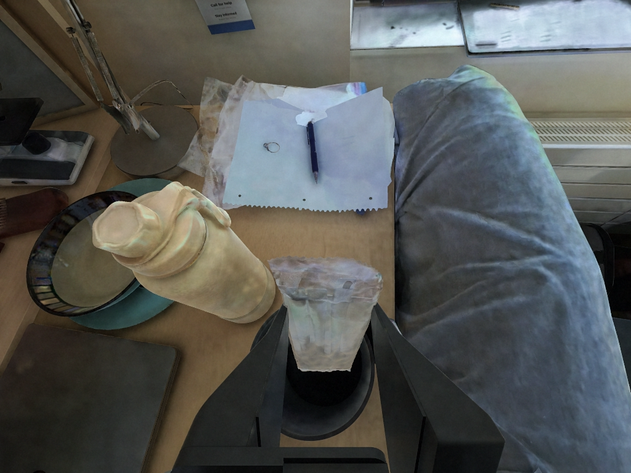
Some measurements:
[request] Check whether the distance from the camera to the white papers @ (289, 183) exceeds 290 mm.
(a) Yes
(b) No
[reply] a
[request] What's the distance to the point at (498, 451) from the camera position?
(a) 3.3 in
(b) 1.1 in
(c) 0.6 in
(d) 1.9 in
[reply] a
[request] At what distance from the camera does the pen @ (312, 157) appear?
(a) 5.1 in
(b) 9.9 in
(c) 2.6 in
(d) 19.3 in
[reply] d
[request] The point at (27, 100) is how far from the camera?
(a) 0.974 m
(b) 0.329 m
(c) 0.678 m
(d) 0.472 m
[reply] d
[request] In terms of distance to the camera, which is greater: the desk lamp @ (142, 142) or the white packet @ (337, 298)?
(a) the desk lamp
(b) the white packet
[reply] a
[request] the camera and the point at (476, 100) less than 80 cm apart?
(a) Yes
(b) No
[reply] a
